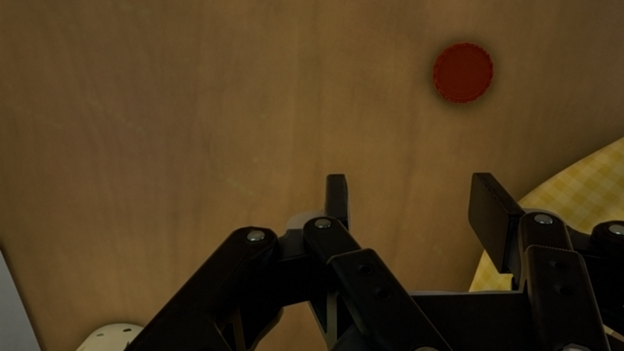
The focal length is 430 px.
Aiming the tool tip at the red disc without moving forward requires 1.6 in right and 1.4 in up.
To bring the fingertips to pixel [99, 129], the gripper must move 6.1 in left, 0.2 in up and 2.8 in forward.
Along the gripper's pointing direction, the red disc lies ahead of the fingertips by 2.9 in.
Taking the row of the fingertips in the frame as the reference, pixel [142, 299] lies below it.
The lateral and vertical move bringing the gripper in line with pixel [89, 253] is 6.9 in left and 2.8 in down.
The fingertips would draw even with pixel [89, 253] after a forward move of 2.8 in.
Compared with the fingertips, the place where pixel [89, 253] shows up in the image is lower.
